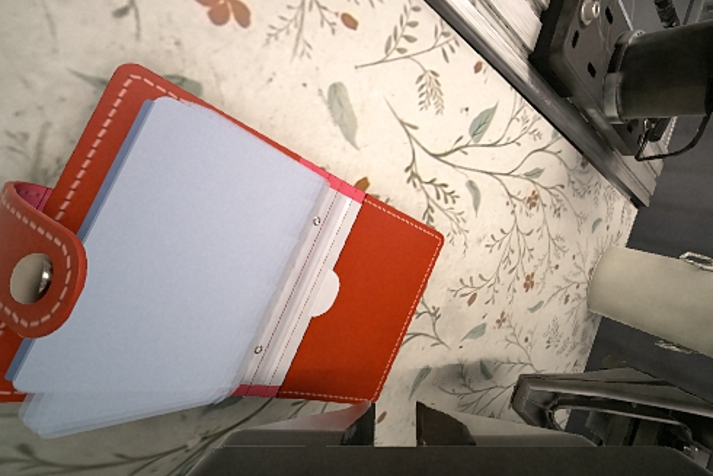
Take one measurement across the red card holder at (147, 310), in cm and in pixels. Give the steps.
Physical span ≈ 9.8 cm
Edges: (121, 423), (271, 140)
Span in pixels = √((271 − 121)² + (423 − 140)²) = 320 px
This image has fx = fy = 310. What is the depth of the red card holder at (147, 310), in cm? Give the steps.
Distance from the camera = focal length × physical span / span in pixels = 310 × 9.8 / 320 = 9.5 cm
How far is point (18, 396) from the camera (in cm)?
9.1
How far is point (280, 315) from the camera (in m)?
0.137
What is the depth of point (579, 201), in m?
0.312
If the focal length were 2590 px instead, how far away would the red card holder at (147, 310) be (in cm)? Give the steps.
Distance from the camera = focal length × physical span / span in pixels = 2590 × 9.8 / 320 = 79.3 cm
